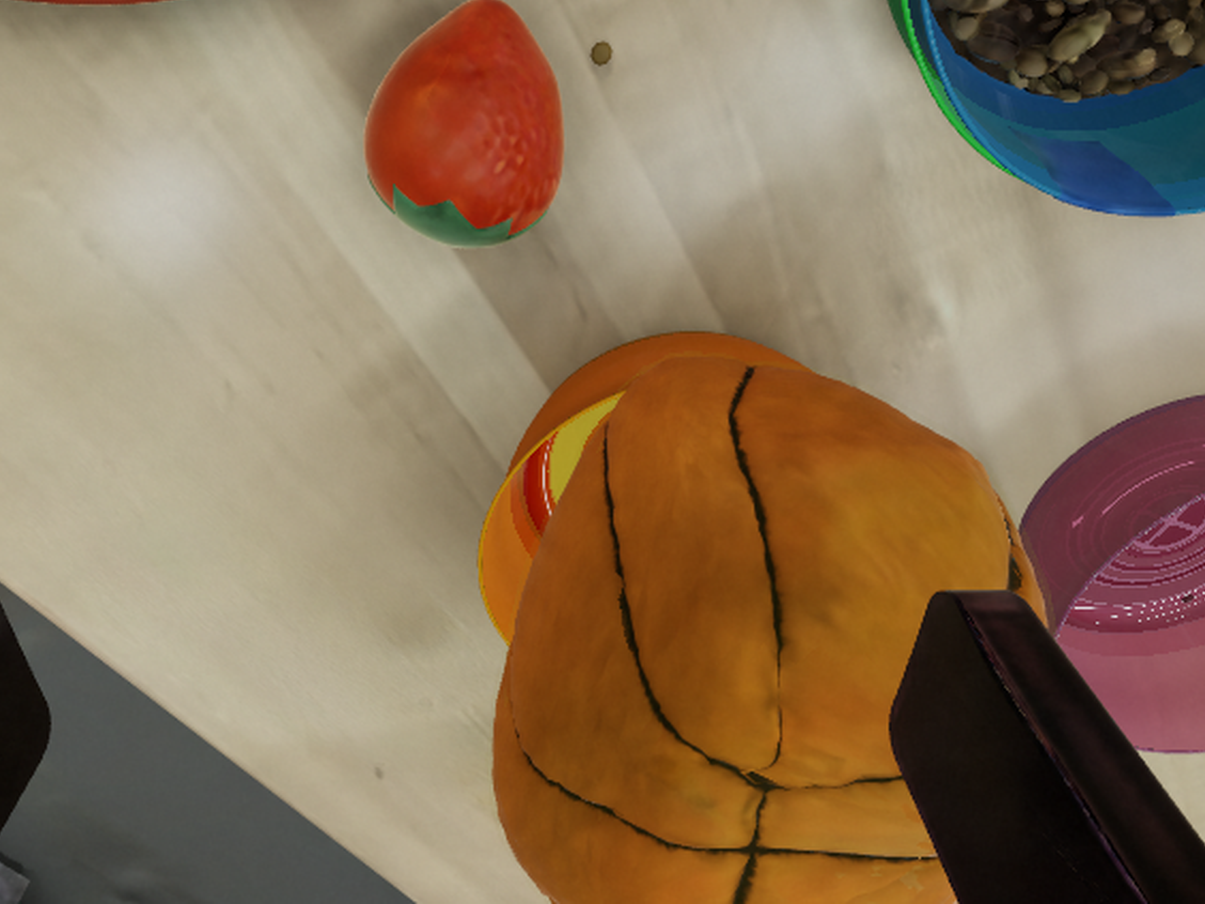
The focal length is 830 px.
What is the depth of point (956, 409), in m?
0.25
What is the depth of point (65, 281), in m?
0.23
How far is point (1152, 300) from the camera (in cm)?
22.9
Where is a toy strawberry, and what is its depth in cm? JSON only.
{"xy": [439, 137], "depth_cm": 16.3}
